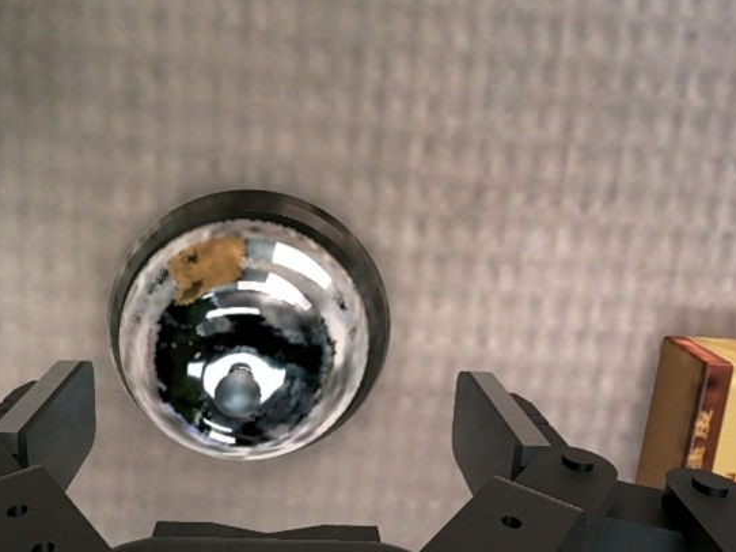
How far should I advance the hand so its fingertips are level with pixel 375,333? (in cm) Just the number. 2.6
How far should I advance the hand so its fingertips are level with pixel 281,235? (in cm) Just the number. 1.5
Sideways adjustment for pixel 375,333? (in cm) right: 2.8
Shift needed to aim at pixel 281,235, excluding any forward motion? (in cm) right: 0.1, up: 3.7
